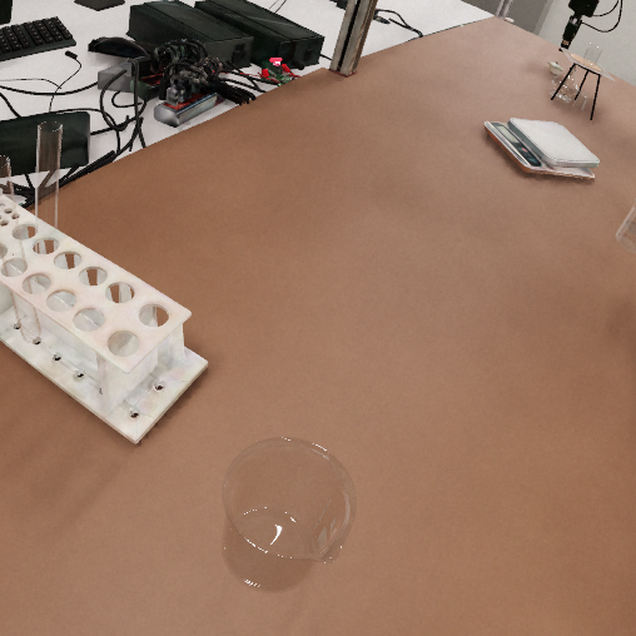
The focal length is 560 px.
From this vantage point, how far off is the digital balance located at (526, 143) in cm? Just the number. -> 90.3
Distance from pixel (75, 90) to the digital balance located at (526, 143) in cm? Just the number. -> 74.8
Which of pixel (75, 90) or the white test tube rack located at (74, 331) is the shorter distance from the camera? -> white test tube rack located at (74, 331)
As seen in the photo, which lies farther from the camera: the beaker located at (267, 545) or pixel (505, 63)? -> pixel (505, 63)
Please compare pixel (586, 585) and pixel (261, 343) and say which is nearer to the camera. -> pixel (586, 585)
